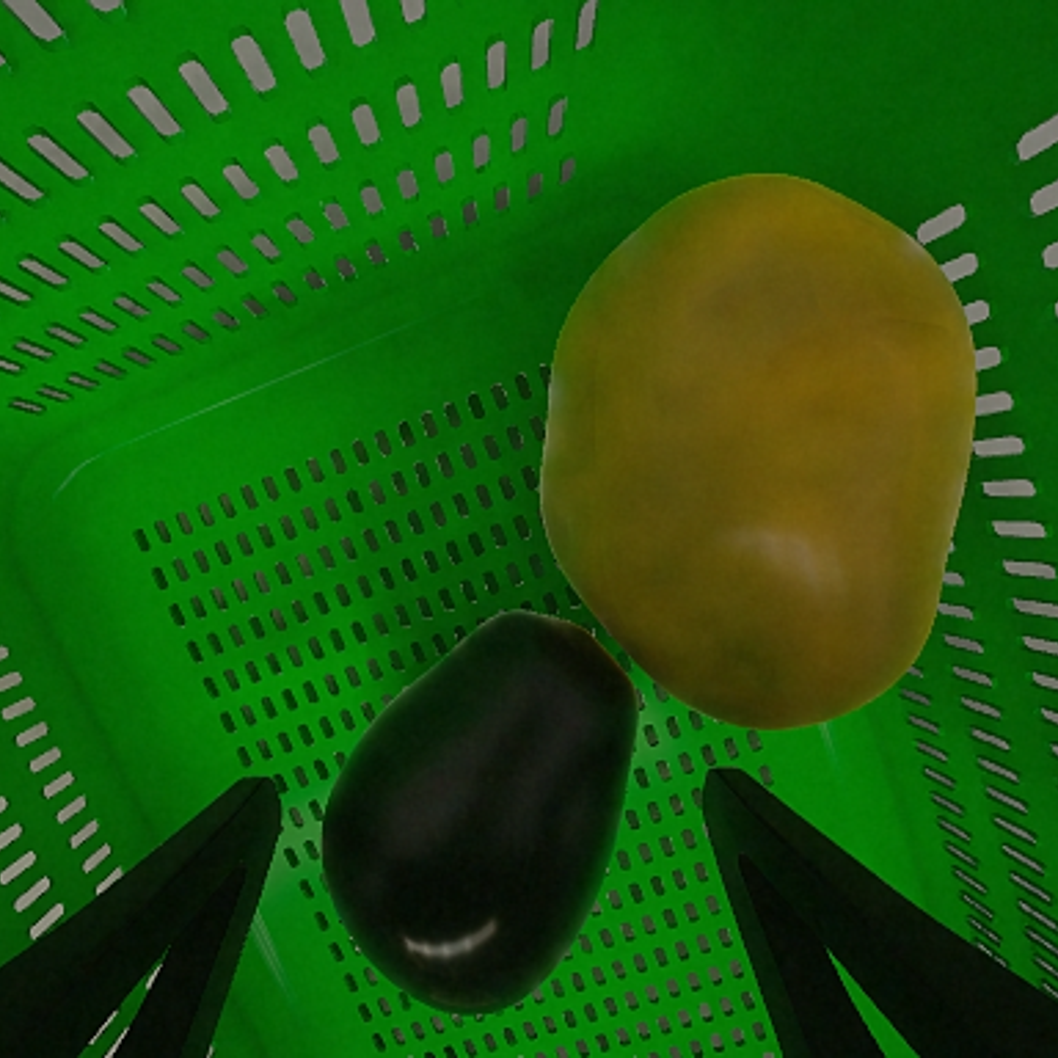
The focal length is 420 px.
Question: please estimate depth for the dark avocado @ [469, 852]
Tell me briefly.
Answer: The depth of the dark avocado @ [469, 852] is 0.067 m.

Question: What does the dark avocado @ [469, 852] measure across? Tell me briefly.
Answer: The width of the dark avocado @ [469, 852] is 0.052 m.

